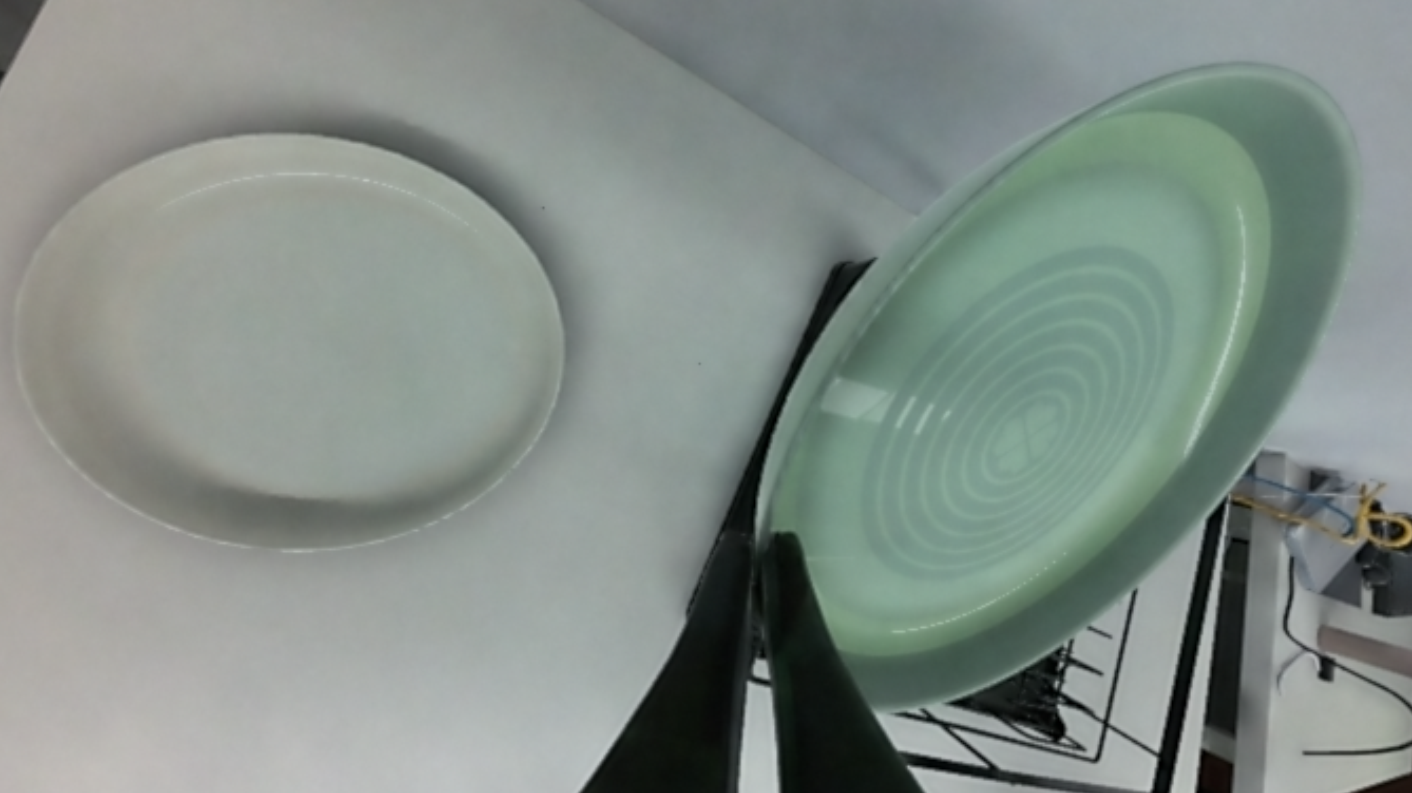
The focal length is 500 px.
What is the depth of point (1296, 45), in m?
0.223
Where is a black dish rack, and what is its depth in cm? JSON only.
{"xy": [1182, 690], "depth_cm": 41.8}
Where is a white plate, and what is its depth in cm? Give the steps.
Position in the image: (210, 268)
Edge pixels: (287, 133), (287, 552)
Size in the image = 552 - 133 = 419 px
Actual size ~ 18.3 cm
Distance = focal length * actual size / size in the image = 500 * 18.3 / 419 = 21.8 cm
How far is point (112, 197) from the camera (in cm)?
19.2
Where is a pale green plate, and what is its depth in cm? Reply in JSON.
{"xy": [1206, 222], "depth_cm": 13.0}
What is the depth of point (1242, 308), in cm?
15.3
